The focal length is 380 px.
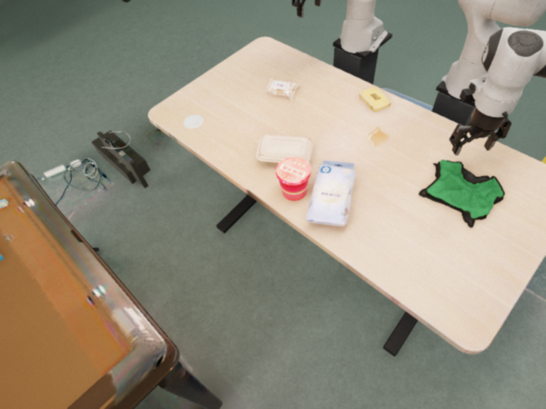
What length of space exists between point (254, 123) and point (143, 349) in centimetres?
87.5

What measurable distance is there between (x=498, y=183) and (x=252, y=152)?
802 mm

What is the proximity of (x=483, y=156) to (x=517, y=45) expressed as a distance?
0.525 meters

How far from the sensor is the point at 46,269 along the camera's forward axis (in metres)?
1.107

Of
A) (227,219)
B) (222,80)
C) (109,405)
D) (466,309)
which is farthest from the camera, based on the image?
(227,219)

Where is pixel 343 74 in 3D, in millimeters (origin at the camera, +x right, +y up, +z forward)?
(291, 534, 1574)

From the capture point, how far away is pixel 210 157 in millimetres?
1365

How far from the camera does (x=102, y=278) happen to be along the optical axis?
1.067 metres

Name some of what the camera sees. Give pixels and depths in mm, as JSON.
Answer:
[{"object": "yellow sponge", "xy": [379, 101], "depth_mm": 1432}, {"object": "red container", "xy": [290, 192], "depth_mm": 1187}, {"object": "green cloth", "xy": [454, 194], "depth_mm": 1158}]

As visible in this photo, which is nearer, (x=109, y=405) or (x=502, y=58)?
(x=502, y=58)

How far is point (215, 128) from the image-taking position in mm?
1453

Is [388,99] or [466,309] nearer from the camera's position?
[466,309]

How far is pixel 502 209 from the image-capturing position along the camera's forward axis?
114.6 centimetres

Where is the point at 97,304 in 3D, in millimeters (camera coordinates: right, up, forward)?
(-474, -271, 1030)

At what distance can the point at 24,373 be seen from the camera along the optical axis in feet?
3.086

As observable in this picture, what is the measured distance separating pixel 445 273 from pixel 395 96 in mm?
741

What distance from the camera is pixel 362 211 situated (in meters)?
1.181

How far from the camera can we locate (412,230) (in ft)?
3.705
